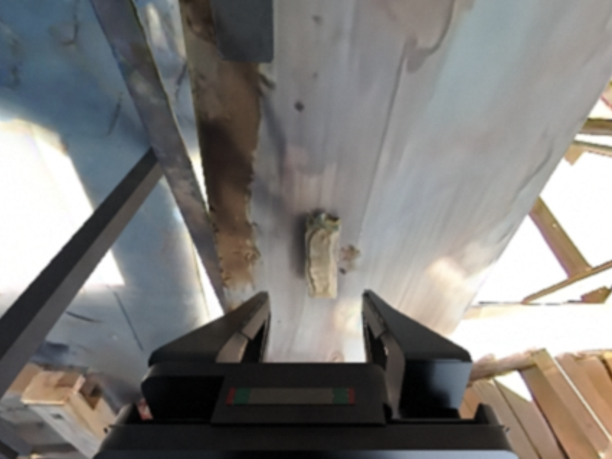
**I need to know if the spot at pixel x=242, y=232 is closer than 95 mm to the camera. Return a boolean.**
false

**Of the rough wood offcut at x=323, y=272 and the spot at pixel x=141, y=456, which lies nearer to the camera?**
the spot at pixel x=141, y=456

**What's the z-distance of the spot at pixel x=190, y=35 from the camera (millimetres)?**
146 mm

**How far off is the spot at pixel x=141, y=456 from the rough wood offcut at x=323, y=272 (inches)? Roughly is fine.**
5 in

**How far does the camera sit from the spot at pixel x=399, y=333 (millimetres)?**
113 mm

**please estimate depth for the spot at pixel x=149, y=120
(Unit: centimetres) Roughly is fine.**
32 cm

